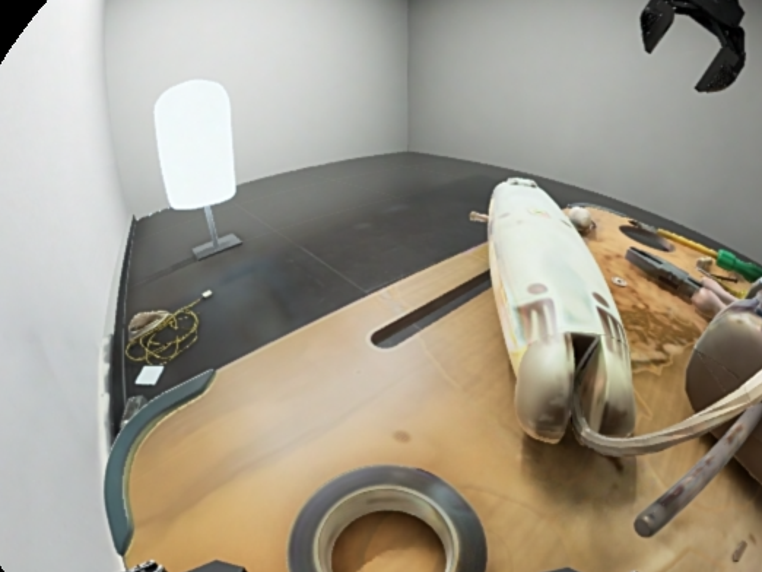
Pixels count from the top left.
(1) Quick one: gripper-relative move to the white plastic appliance housing, all three components? Reply in plain English.
Solution: About 61 millimeters right, 52 millimeters up and 49 millimeters forward.
(2) How far must the arm move sideways so the gripper is aligned with point column 374, row 431? Reply in plain English.
Solution: Approximately 9 millimeters left.
(3) Measure the sideways offset of the tape roll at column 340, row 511 from the jaws. Reply in plain English.
Solution: Close to 15 millimeters left.
(4) Moving forward 50 millimeters along where it's aimed, does the hand stay short of point column 243, row 393? (Y/N)
Solution: Y.
(5) If I wanted my jaws lined up with the pink handled pliers, how far would I slide sideways? Reply in plain English.
Solution: That's 242 millimeters right.
